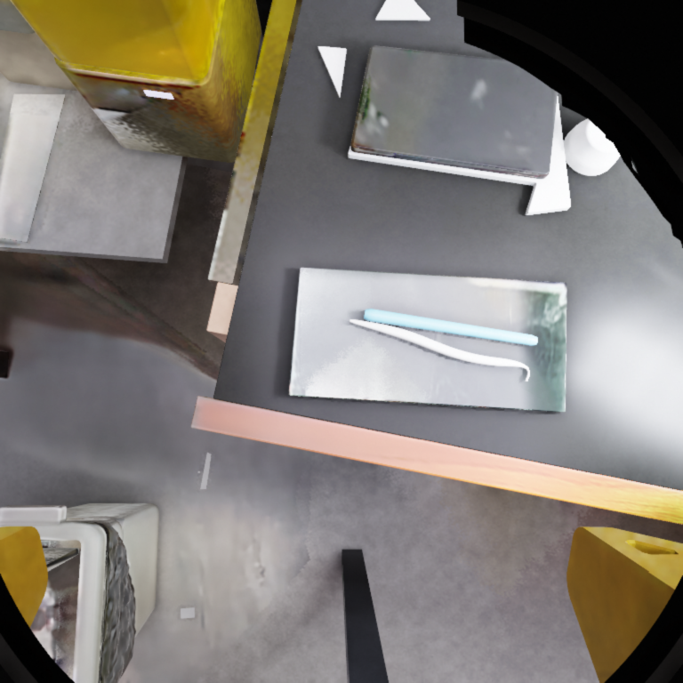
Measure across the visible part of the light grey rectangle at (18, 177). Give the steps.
Real span ≈ 17.6 cm
Opposite edges: (4, 238), (39, 94)
Span in pixels = √((39 - 4)² + (238 - 94)²) = 148 px
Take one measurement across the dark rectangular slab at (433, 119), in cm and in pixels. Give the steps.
Real span ≈ 15.8 cm
Opposite edges: (358, 104), (563, 147)
Span in pixels = √((563 - 358)² + (147 - 104)²) = 209 px
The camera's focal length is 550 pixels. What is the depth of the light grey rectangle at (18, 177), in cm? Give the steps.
Depth = focal length · real span / span in pixels = 550 · 17.6 / 148 = 65.4 cm
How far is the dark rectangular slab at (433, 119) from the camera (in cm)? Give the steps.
Depth = focal length · real span / span in pixels = 550 · 15.8 / 209 = 41.6 cm
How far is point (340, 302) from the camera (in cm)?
39.5
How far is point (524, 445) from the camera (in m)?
0.39
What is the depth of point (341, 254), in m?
0.41
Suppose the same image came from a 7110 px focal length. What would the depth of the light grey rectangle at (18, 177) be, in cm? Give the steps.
Depth = focal length · real span / span in pixels = 7110 · 17.6 / 148 = 845.5 cm
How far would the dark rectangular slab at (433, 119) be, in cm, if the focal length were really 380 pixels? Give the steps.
Depth = focal length · real span / span in pixels = 380 · 15.8 / 209 = 28.7 cm
